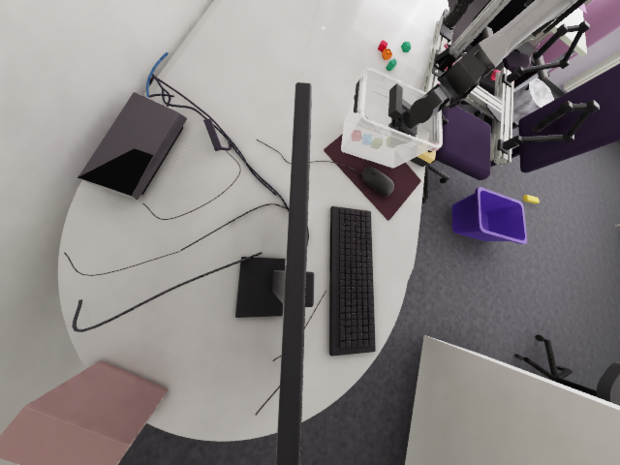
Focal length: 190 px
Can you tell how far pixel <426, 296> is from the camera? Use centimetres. 159
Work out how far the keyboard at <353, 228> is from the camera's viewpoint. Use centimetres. 64
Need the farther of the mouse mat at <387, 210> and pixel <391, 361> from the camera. pixel <391, 361>
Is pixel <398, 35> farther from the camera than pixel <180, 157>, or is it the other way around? pixel <398, 35>
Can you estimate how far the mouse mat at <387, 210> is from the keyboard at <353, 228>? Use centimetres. 18
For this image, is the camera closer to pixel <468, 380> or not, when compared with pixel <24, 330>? No.
